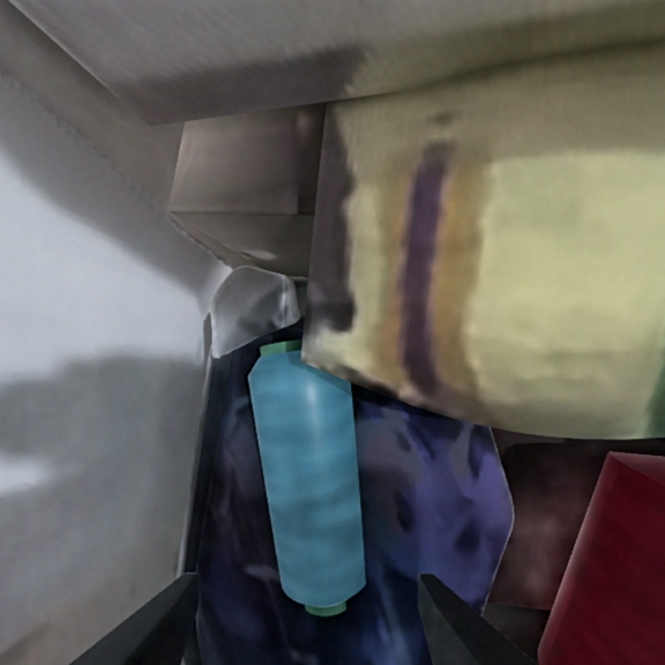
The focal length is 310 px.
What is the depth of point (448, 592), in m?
0.078
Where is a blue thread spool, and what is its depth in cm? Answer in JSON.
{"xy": [294, 421], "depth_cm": 13.2}
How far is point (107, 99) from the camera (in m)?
0.124
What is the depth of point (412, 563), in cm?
13.4
